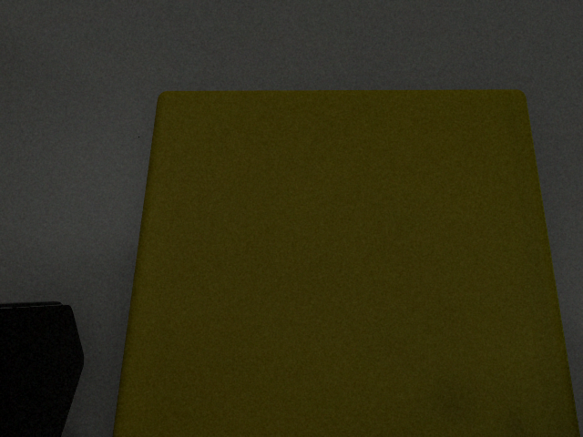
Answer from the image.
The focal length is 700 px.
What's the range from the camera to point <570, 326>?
About 12.8 centimeters
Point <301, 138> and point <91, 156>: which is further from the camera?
Point <91, 156>
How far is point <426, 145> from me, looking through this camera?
About 8.8 centimeters
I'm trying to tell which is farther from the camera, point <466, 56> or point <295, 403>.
Point <466, 56>
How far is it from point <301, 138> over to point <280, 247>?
About 1.5 centimeters
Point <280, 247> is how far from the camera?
About 8.2 centimeters
